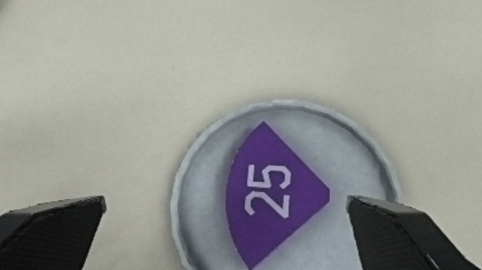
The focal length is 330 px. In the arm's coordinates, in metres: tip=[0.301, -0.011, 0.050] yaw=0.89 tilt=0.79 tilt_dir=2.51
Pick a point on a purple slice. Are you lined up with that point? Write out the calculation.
Purple slice: at (255, 196)
Going straight down, the gripper lands at: (240, 229)
Gap right in the picture ≈ 0.007 m
Gap up in the picture ≈ 0.015 m
Picture right, in the arm's axes = (cos(yaw), sin(yaw)) = (cos(0.89), sin(0.89)) = (0.629, 0.777)
Picture up, in the arm's axes = (-sin(yaw), cos(yaw)) = (-0.777, 0.629)
Move = gap right × picture right + gap up × picture up = 0.007 × (0.629, 0.777) + 0.015 × (-0.777, 0.629) = (-0.007, 0.015) m
Target = tip + move = (0.301, -0.011) + (-0.007, 0.015) = (0.294, 0.004) m
Distance to move = √((-0.007)² + 0.015²) = 0.017 m
Lined up (within 0.02 m)? 0.017 < 0.02, so yes
